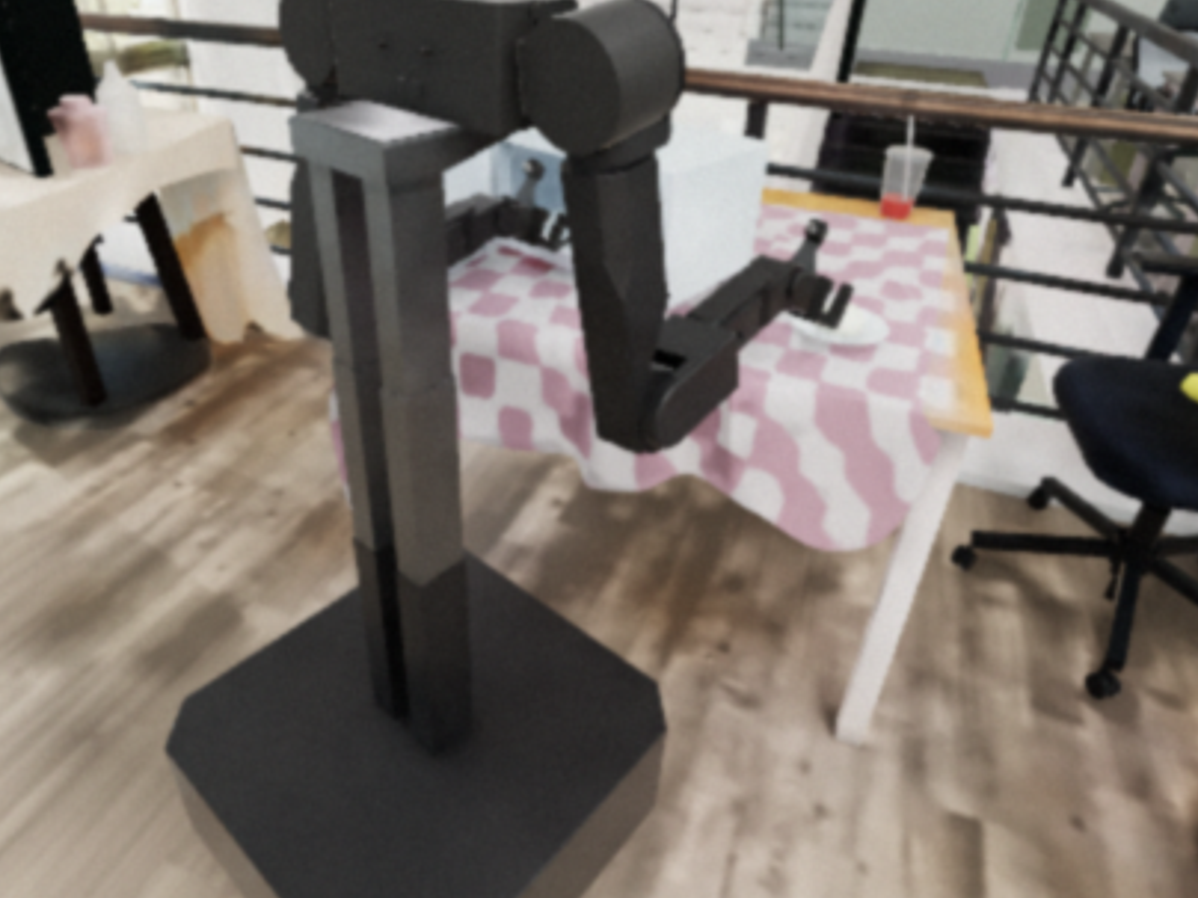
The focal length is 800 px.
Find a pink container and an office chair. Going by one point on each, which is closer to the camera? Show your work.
Pink container: at (90, 120), depth ≈ 189.7 cm
Office chair: at (1160, 457), depth ≈ 147.3 cm
Depths: 147.3 < 189.7
Closer to the camera: office chair
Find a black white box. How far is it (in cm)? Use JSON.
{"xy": [13, 54], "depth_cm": 171.7}
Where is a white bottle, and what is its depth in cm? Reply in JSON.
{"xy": [123, 102], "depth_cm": 201.2}
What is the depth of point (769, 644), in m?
1.724
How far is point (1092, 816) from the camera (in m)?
1.412
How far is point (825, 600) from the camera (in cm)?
184.1
